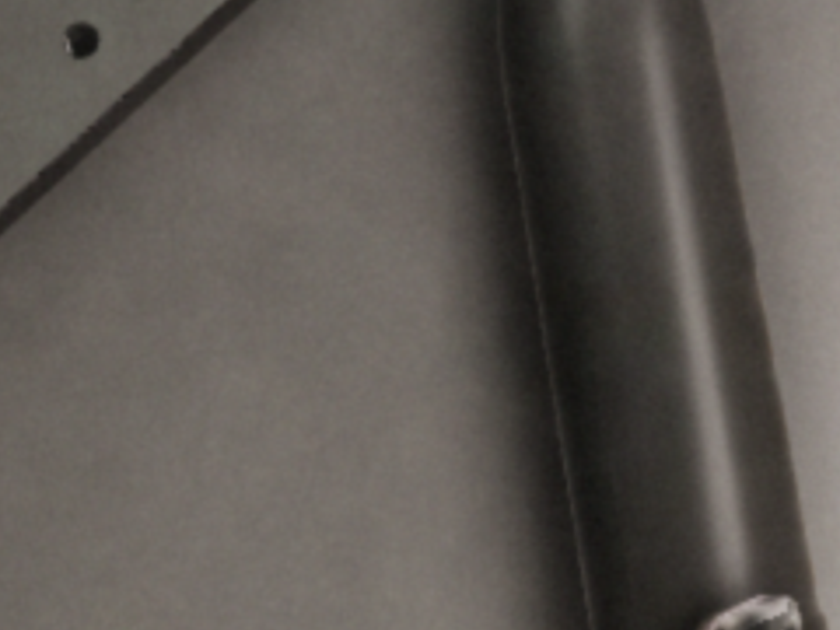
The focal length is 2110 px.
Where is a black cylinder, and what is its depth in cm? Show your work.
Position in the image: (624, 92)
Edges: (542, 318), (759, 279)
Span in pixels = sqrt((759 - 542)^2 + (318 - 279)^2) = 220 px
Physical span: about 3.8 cm
Depth = focal length * physical span / span in pixels = 2110 * 3.8 / 220 = 36.4 cm
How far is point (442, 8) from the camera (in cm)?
39.7
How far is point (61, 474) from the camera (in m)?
0.374
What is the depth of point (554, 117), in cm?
36.0
